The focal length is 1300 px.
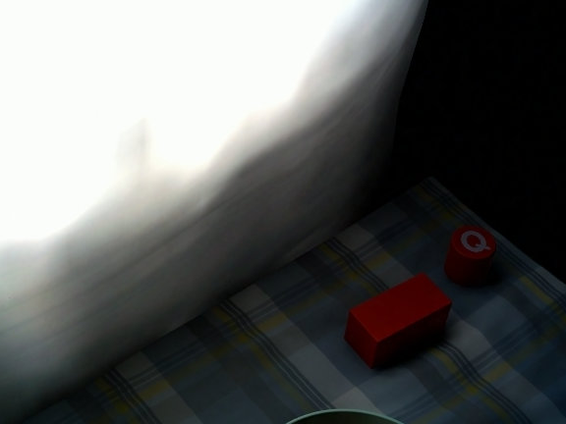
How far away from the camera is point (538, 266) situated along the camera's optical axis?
0.867 metres

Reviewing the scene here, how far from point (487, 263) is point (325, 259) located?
105mm

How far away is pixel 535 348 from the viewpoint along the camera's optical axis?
81.8 centimetres

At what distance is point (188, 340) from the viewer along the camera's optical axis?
0.801m

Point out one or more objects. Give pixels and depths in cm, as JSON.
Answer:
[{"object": "red block", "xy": [375, 328], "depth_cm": 78.3}, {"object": "red cylinder", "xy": [471, 255], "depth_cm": 82.9}]

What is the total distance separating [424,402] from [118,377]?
18.4 cm

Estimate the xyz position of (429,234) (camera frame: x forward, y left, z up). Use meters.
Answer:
(0.880, -0.099, -0.015)

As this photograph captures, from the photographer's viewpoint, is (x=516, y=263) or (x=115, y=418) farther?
(x=516, y=263)

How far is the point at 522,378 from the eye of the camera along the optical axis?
802 millimetres

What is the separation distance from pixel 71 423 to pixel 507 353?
273mm

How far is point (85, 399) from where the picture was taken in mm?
764

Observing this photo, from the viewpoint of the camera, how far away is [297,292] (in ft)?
2.735

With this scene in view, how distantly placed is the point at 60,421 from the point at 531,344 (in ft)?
0.971

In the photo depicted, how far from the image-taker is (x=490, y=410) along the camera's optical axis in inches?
30.66

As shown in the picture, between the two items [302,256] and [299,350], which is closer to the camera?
[299,350]

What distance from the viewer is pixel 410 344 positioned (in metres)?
0.805

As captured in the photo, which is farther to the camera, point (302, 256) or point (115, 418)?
point (302, 256)

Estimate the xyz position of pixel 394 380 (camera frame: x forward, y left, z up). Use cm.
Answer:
(79.1, -6.8, -10.2)
